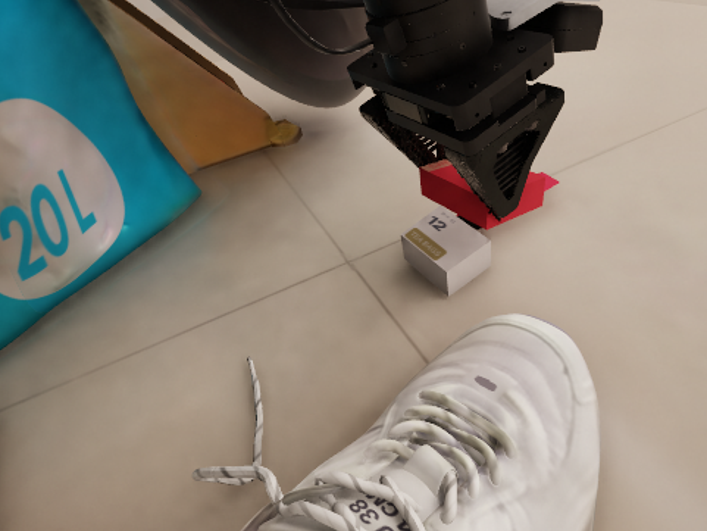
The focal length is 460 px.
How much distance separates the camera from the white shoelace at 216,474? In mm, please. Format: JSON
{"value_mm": 186}
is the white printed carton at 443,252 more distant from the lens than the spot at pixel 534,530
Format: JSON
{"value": true}
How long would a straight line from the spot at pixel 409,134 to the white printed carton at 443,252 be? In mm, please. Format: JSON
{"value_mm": 87}
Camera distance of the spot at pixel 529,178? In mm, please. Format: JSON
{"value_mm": 292}
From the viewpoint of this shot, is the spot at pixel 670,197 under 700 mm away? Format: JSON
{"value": true}
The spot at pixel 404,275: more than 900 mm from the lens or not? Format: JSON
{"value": false}
